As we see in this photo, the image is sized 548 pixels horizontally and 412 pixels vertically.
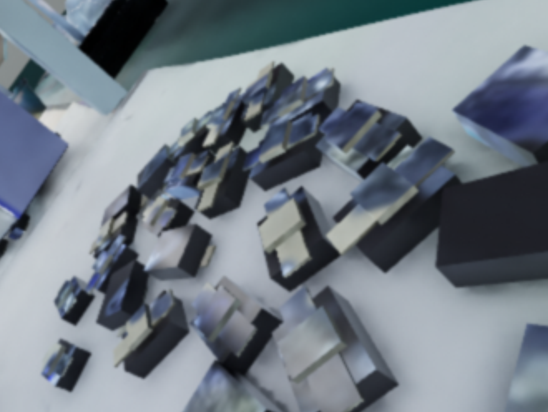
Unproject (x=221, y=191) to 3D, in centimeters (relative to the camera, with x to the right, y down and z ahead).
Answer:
(-2.1, -0.5, 17.5)

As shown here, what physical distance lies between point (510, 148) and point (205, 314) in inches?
3.43

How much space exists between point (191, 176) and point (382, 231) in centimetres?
12.0

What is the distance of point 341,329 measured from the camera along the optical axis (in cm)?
9.6

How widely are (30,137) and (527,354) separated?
59.2cm

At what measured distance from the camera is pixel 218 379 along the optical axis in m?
0.110

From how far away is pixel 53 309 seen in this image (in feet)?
0.873

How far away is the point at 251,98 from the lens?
7.95 inches

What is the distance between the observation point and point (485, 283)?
0.088 m

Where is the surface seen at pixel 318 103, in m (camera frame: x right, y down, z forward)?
(0.015, -0.035, 0.163)

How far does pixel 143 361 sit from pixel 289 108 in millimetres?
106

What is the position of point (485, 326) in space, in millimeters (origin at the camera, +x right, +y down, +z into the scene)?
(40, 23, 86)

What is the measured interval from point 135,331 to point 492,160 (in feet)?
0.399

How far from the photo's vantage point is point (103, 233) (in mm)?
239

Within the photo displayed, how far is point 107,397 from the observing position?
6.40 inches

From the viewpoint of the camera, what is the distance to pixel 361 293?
11.0 cm

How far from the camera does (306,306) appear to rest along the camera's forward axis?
0.347ft
